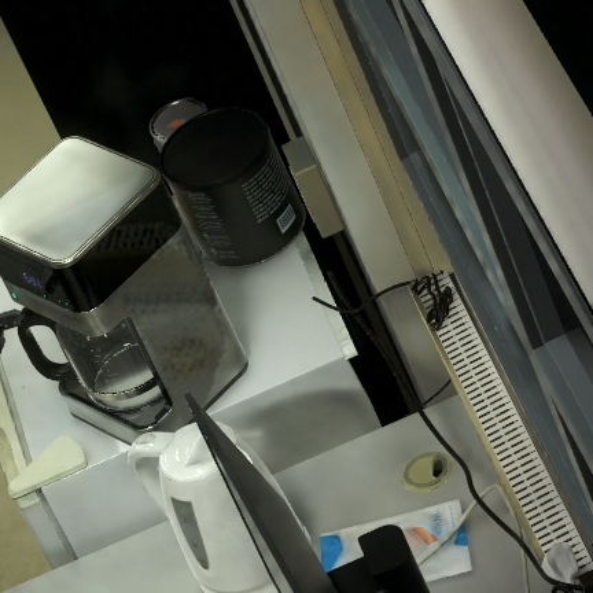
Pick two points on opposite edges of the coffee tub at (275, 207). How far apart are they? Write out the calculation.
True size: about 15.7 cm
Edge pixels: (193, 234), (294, 186)
Size in pixels = sqrt((294 - 193)^2 + (234 - 186)^2) = 112 px
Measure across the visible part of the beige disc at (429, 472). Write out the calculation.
True size: about 7.1 cm
Edge pixels: (400, 472), (451, 472)
Size in pixels = 451 - 400 = 51 px
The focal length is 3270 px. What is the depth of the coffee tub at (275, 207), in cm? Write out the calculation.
Distance from the camera = focal length * true size / size in pixels = 3270 * 15.7 / 112 = 458.4 cm
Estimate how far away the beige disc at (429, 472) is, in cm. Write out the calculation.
Distance from the camera = focal length * true size / size in pixels = 3270 * 7.1 / 51 = 455.2 cm
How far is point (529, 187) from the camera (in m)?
2.43
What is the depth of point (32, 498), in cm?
446.3
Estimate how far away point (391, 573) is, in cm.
371.7
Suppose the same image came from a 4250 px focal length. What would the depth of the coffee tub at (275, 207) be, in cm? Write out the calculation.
Distance from the camera = focal length * true size / size in pixels = 4250 * 15.7 / 112 = 595.8 cm
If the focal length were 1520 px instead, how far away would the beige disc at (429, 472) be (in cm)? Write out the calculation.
Distance from the camera = focal length * true size / size in pixels = 1520 * 7.1 / 51 = 211.6 cm
